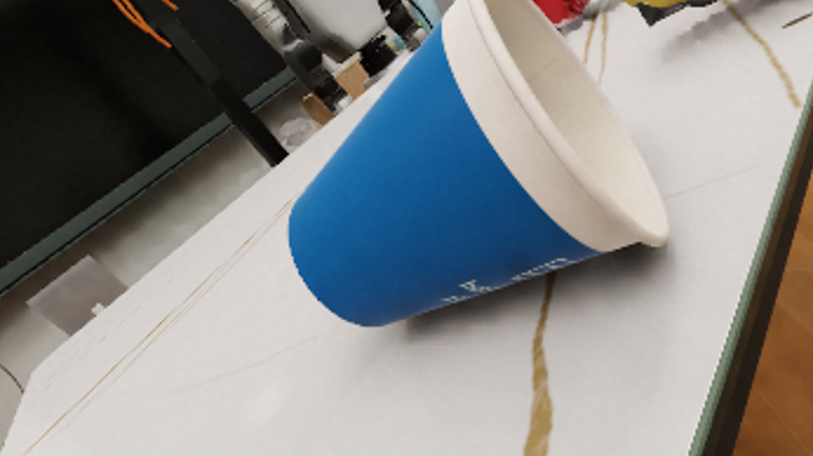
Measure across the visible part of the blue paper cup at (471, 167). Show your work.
Physical size ≈ 11.8 cm
Opposite edges: (303, 280), (596, 84)
Size in pixels = √((596 − 303)² + (280 − 84)²) = 353 px
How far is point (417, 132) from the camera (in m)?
0.111
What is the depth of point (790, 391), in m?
0.786
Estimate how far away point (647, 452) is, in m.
0.088
